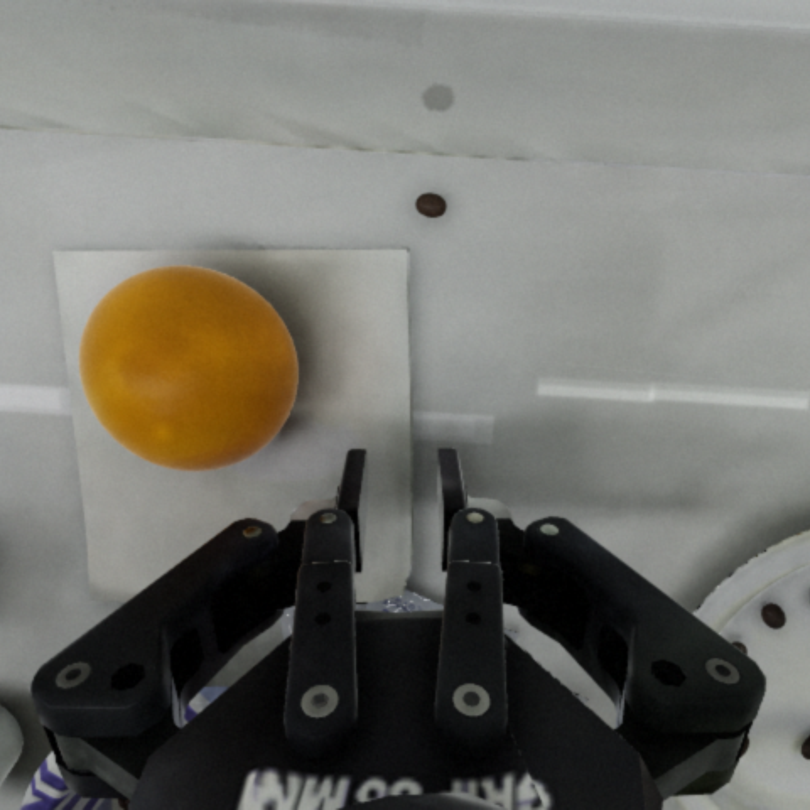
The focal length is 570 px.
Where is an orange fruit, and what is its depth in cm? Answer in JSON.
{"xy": [218, 345], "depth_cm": 15.5}
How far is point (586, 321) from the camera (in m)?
0.204
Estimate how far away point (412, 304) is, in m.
0.204
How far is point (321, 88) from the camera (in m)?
0.138
